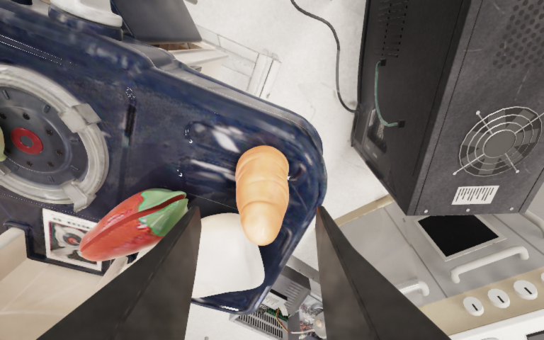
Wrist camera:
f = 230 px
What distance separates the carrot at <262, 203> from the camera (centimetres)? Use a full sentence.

The carrot at <262, 203> has a depth from the camera of 9.6 cm.

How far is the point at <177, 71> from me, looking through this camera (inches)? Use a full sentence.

The point at <177, 71> sits 5.5 in from the camera.

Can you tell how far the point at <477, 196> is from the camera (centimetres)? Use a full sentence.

The distance between the lens and the point at <477, 196> is 37.3 cm.

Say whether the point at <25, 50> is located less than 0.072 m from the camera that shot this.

No

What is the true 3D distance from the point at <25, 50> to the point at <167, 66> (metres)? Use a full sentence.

The point at <25, 50> and the point at <167, 66> sit about 0.061 m from each other.

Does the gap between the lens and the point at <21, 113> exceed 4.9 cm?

Yes

